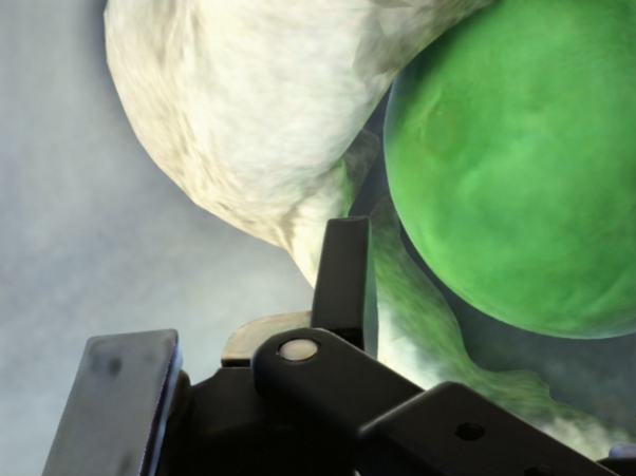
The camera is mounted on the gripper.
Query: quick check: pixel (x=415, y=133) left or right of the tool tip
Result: left
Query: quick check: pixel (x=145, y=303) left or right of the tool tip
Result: left
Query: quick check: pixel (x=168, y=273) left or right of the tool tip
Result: left
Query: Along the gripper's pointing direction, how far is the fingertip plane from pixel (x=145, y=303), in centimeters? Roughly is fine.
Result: 4
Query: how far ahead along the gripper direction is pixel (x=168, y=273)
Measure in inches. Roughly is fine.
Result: 2
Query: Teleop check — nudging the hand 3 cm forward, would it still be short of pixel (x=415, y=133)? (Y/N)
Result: N
